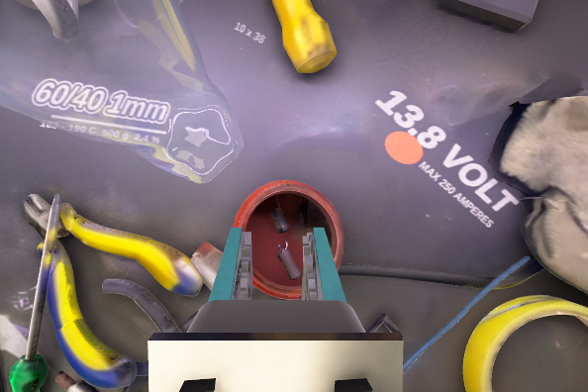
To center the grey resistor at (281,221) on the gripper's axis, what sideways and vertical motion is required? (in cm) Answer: 0.2 right and 2.1 down
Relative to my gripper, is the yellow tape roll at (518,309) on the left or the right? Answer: right
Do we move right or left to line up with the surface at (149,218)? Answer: left
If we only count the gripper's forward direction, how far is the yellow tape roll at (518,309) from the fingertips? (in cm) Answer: 4.2
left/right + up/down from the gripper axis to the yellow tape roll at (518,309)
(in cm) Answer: 13.2 right and 6.7 down
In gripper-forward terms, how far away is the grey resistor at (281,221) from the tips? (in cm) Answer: 5.8
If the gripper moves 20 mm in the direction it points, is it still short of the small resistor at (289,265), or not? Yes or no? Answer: Yes
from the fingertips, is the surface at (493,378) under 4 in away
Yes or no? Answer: No
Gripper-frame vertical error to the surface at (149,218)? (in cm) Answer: 3.4 down
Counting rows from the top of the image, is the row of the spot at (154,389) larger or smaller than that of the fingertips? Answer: Larger
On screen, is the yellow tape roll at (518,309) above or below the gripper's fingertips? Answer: Below
